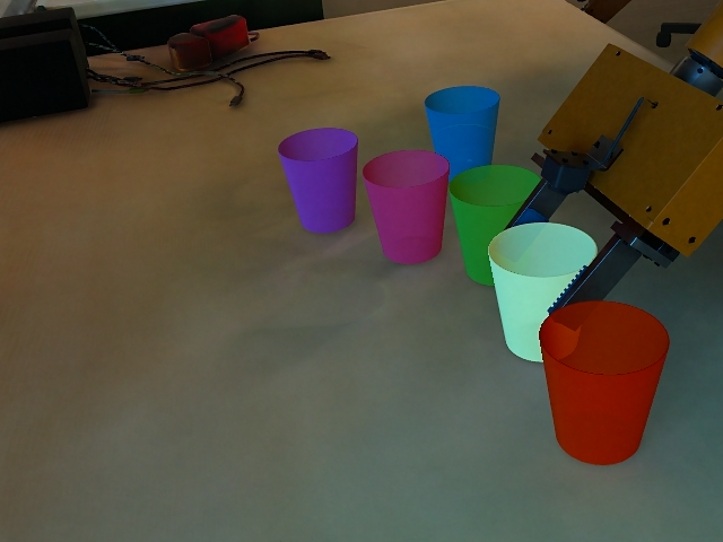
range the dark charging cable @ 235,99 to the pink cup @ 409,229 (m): 0.505
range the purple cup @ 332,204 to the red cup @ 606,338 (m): 0.331
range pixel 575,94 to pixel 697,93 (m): 0.115
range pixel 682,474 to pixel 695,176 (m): 0.183
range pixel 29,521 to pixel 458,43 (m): 0.961
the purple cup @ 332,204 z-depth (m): 0.820
